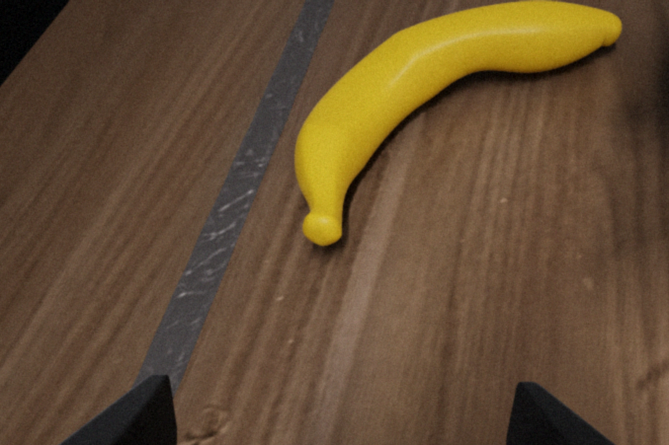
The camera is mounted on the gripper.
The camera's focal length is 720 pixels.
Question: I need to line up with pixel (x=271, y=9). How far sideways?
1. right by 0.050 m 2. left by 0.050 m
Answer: 2

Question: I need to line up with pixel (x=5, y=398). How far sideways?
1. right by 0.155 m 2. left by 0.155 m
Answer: 2

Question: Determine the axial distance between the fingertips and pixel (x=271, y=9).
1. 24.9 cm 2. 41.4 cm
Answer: 2

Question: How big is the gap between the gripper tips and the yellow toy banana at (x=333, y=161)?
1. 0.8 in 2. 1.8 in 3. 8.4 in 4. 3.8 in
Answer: 3

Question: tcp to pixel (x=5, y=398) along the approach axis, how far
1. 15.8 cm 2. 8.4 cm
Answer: 1

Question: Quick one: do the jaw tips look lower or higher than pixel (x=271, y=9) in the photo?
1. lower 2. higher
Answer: 1

